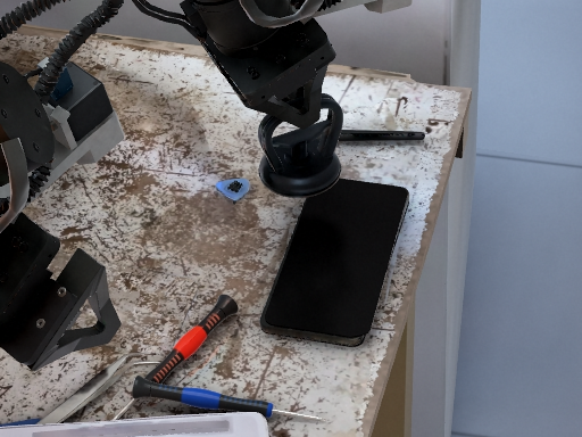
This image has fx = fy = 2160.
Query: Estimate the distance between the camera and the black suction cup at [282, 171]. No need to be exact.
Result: 5 feet
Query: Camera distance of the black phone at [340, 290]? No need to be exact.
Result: 5 feet
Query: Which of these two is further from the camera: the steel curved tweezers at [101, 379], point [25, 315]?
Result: the steel curved tweezers at [101, 379]
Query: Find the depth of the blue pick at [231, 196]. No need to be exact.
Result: 5 feet
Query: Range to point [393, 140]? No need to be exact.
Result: 5 feet
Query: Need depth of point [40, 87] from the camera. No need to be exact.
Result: 4 feet
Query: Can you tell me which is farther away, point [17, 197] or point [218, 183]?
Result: point [218, 183]
